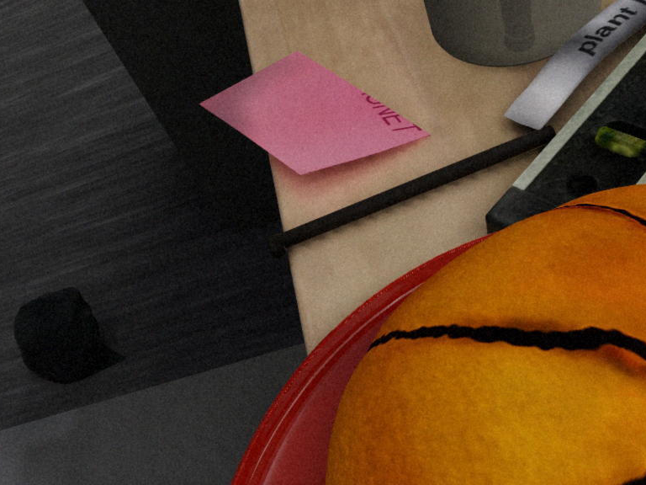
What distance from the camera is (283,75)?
0.358 m

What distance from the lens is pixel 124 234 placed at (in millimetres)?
1768

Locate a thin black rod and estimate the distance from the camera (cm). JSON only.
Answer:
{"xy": [306, 232], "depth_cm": 28.6}

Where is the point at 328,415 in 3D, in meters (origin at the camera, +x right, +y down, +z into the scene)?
(0.002, 0.058, 0.225)

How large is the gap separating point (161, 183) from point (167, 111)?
0.540 metres

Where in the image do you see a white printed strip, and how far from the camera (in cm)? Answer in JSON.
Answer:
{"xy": [564, 78], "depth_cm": 29.3}

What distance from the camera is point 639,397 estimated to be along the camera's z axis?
0.112 meters

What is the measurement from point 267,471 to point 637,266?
0.443ft

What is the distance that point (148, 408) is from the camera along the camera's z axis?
56.41 inches

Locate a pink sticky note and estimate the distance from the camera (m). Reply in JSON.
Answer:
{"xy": [337, 125], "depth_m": 0.320}

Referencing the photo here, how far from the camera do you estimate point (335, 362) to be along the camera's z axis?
9.15 inches

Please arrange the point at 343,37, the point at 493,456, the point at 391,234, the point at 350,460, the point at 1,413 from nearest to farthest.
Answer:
the point at 493,456
the point at 350,460
the point at 391,234
the point at 343,37
the point at 1,413

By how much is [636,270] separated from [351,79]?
23.8cm

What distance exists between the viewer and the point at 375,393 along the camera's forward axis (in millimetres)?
141

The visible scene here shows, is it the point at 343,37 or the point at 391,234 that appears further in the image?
the point at 343,37

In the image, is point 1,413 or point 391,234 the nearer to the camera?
point 391,234

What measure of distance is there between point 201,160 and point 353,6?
1107mm

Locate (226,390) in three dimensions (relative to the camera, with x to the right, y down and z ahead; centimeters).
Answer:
(-20.4, 31.2, 140.7)

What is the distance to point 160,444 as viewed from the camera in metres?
1.376

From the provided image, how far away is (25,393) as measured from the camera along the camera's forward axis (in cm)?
154.9
